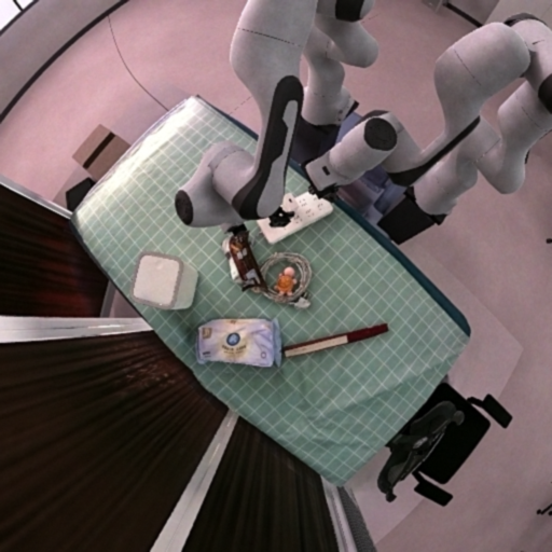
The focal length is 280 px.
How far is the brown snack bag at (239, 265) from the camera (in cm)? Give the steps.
Physical span ≈ 8.2 cm
Opposite edges: (230, 268), (256, 260)
Span in the image = √((256 − 230)² + (268 − 260)²) = 27 px
Depth = focal length × physical span / span in the image = 280 × 8.2 / 27 = 85.0 cm
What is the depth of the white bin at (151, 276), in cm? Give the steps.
Physical span ≈ 14.2 cm
Opposite edges: (158, 308), (170, 254)
Span in the image = √((170 − 158)² + (308 − 254)²) = 55 px
Depth = focal length × physical span / span in the image = 280 × 14.2 / 55 = 72.3 cm
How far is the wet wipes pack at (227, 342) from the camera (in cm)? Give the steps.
Physical span ≈ 24.7 cm
Opposite edges: (196, 342), (281, 342)
Span in the image = 281 − 196 = 85 px
Depth = focal length × physical span / span in the image = 280 × 24.7 / 85 = 81.4 cm
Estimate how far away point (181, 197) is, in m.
0.491
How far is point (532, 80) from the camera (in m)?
0.245
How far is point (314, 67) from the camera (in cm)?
65.3
